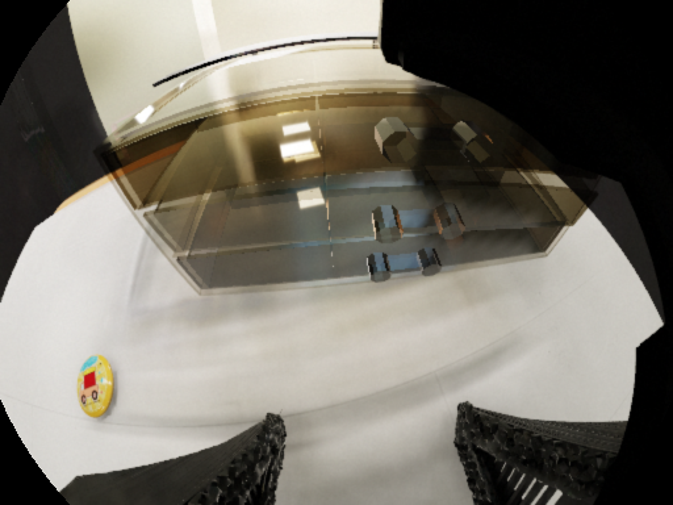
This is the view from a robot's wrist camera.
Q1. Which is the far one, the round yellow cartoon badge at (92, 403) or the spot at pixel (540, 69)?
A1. the round yellow cartoon badge at (92, 403)

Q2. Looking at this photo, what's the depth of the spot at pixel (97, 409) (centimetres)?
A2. 7.9 cm

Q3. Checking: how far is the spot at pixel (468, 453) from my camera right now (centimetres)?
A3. 6.2 cm

